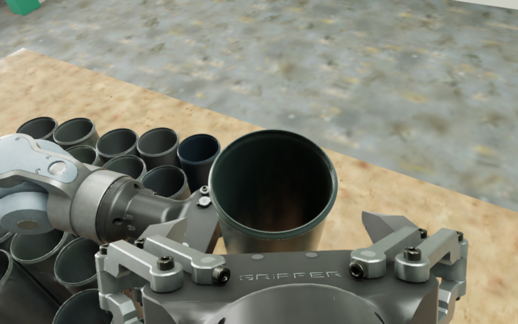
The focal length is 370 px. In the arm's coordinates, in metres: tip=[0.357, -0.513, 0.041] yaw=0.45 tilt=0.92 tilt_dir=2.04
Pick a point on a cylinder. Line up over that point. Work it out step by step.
Cylinder: at (299, 181)
Spot straight below the gripper: (274, 269)
Error right in the picture ~ 0.026 m
Error up in the picture ~ 0.071 m
Picture right, in the arm's axes = (cos(yaw), sin(yaw)) = (cos(0.45), sin(0.45)) = (0.900, 0.435)
Picture up, in the arm's axes = (-sin(yaw), cos(yaw)) = (-0.435, 0.900)
Move = error right * picture right + error up * picture up = 0.026 * (0.900, 0.435) + 0.071 * (-0.435, 0.900) = (-0.007, 0.075) m
New position = tip + move = (0.357, -0.513) + (-0.007, 0.075) = (0.350, -0.438) m
Length of the move = sqrt((-0.007)**2 + 0.075**2) = 0.075 m
Lined up before moving (within 0.02 m)? 0.075 >= 0.02, so no
